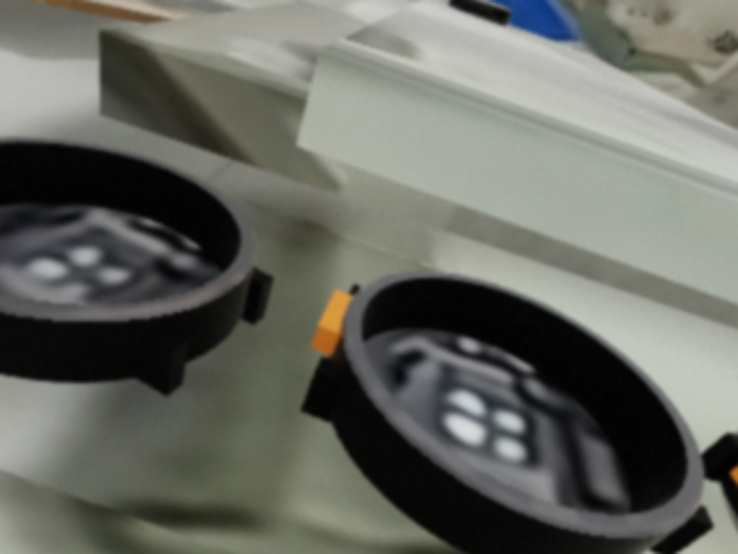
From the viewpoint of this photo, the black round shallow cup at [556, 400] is 8.3 cm away.
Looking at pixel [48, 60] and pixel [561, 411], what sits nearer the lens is pixel [561, 411].
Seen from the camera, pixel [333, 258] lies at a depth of 10.7 cm.
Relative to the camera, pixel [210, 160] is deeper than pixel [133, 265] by 5.5 cm.
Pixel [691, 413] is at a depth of 10.1 cm.
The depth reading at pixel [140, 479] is 4.9 cm.
